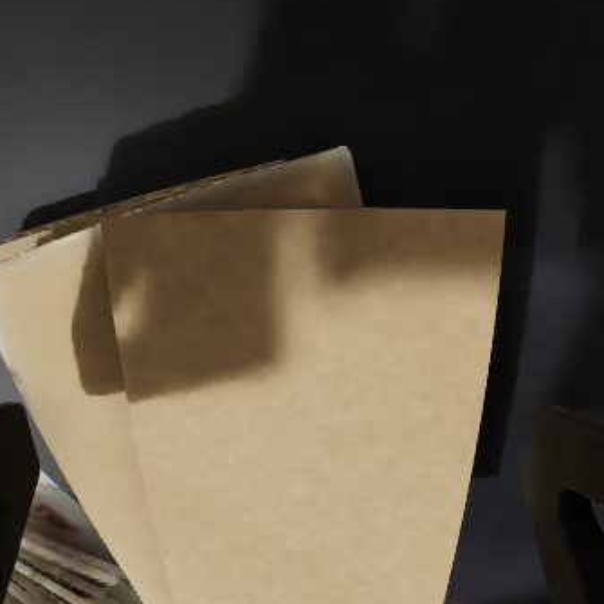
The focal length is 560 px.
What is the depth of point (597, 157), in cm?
11.8
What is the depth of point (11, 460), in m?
0.08
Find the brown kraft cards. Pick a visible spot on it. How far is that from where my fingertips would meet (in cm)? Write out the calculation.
Where the fingertips would meet: at (275, 446), depth ≈ 8.6 cm
Brown kraft cards: at (327, 428), depth ≈ 9.8 cm
Forward = object depth − fingertip depth = 9.8 − 8.6 = 1.2 cm
Right of the fingertips ≈ 0.9 cm
Down from the fingertips ≈ -0.1 cm
Straight-line distance = √(forward² + right² + down²) = √(1.2² + 0.9² + (-0.1)²) = 1.5 cm
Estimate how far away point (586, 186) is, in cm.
12.0
